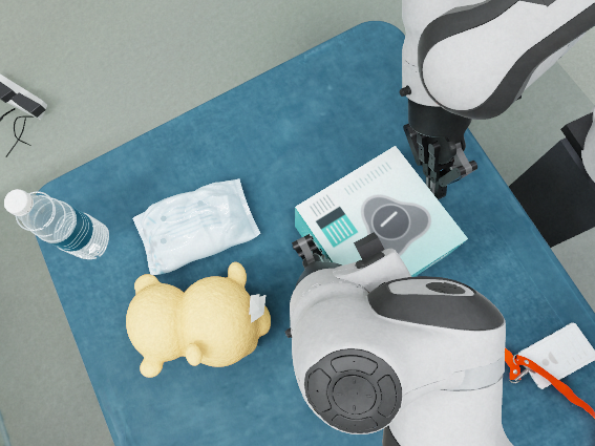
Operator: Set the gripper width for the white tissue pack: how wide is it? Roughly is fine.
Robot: About 10 cm, judging by the image.
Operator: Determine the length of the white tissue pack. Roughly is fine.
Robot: 18 cm end to end.
